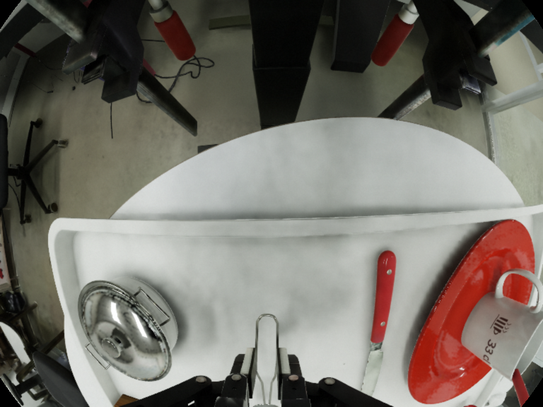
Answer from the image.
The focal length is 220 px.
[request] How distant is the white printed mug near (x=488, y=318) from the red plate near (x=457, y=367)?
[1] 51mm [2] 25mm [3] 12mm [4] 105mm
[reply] 4
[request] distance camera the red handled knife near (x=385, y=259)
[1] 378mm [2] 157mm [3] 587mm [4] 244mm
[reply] 2
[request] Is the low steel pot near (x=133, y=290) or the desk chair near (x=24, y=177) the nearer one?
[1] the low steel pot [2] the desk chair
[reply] 1
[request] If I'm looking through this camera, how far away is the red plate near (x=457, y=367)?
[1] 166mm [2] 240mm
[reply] 1
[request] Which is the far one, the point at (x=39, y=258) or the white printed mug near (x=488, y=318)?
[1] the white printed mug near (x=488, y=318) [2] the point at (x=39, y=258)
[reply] 2
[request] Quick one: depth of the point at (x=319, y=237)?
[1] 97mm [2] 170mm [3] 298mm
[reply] 2
